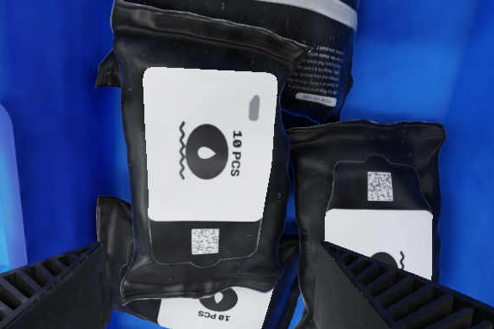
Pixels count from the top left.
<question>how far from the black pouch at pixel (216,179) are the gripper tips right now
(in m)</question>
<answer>0.042 m</answer>
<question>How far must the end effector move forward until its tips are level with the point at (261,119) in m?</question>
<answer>0.033 m</answer>
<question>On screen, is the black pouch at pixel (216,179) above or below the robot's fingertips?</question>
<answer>Above</answer>
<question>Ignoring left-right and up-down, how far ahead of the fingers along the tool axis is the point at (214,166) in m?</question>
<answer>0.034 m</answer>
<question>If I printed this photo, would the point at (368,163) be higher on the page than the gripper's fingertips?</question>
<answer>Yes</answer>
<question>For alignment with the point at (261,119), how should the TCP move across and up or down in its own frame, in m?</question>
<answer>Right: 0.018 m, then up: 0.049 m</answer>
